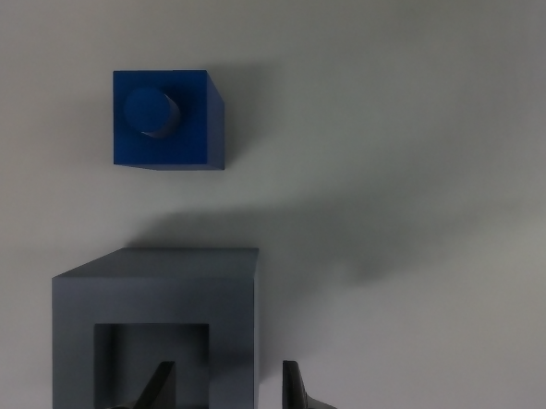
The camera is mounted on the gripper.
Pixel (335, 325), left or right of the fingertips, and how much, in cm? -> 6.1 cm to the right
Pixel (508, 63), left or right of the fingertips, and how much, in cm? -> 17.3 cm to the right
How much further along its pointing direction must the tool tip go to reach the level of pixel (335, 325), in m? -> About 0.084 m
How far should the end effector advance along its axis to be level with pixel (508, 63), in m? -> About 0.085 m
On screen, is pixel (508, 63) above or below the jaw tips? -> Above
